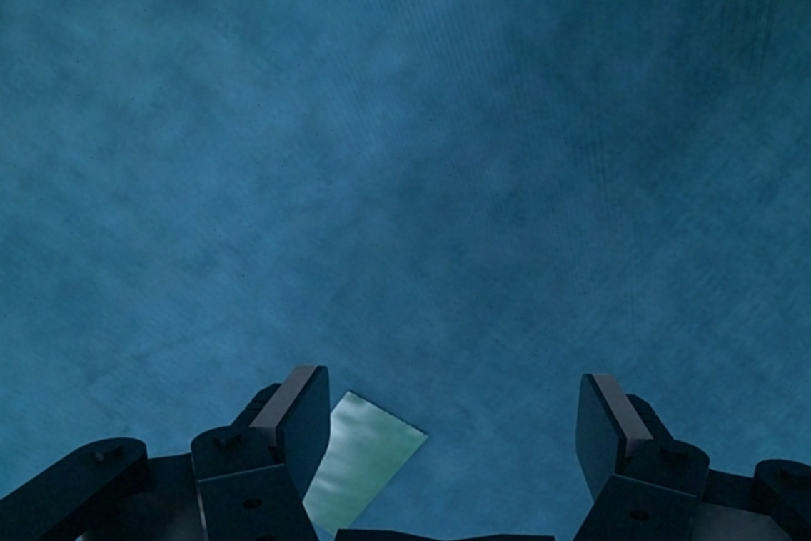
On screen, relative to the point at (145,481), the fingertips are higher.
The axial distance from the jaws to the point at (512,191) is 5.9 inches.
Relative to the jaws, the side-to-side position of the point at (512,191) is 0.9 inches to the right.
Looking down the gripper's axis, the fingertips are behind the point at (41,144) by 5.7 inches.
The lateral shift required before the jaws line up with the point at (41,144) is 7.4 inches to the left.
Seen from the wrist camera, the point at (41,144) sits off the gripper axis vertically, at 2.4 inches up.
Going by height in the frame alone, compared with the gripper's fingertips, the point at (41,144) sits higher.
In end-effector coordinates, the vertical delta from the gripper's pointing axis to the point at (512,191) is 1.6 inches up.
